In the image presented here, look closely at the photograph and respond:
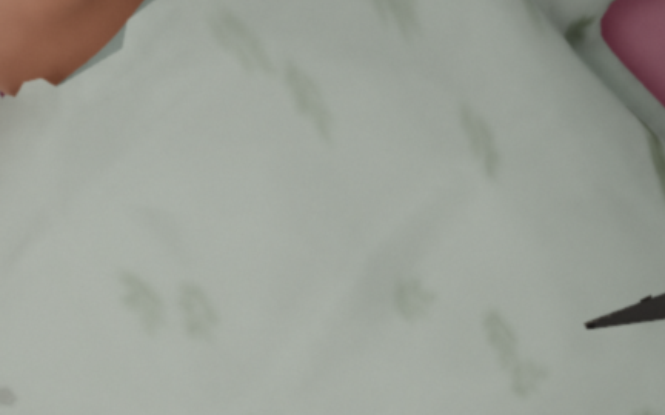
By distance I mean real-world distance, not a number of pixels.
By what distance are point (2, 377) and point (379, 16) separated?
12.8 centimetres

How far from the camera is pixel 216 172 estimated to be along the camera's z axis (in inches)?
17.71

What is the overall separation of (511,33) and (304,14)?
5.2 centimetres

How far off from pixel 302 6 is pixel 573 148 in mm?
74

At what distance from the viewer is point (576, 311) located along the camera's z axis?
1.458 ft

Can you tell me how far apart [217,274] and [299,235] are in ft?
0.071

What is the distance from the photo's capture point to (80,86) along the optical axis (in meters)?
0.461

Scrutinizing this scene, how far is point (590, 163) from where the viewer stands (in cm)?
45.6

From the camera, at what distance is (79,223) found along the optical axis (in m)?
0.452

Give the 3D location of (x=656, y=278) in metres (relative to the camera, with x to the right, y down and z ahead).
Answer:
(0.077, 0.017, 0.451)

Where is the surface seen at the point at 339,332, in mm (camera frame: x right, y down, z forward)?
(2, 29, 440)

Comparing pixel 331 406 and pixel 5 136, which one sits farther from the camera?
pixel 5 136

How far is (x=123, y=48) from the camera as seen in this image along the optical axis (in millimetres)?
460

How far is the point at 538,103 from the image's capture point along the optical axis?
45.8 centimetres

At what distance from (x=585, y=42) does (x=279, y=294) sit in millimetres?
130

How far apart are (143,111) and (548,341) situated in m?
0.111

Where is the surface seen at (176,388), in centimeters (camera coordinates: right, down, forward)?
(-3.7, 4.2, 44.3)

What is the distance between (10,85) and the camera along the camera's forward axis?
0.493 m

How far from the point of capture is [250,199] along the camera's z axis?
44.6 centimetres
